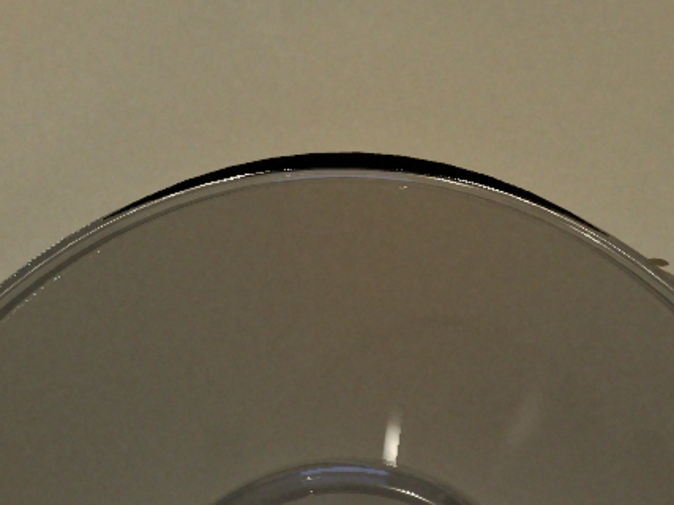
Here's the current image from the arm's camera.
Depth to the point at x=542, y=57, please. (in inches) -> 9.1 in.
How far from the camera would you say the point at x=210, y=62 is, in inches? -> 9.1 in.
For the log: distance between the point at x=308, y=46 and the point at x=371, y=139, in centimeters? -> 4.9 cm.
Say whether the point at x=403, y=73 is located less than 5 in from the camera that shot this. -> No.
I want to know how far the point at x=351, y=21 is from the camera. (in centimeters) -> 24.4 cm.
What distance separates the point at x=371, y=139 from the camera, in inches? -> 8.1 in.
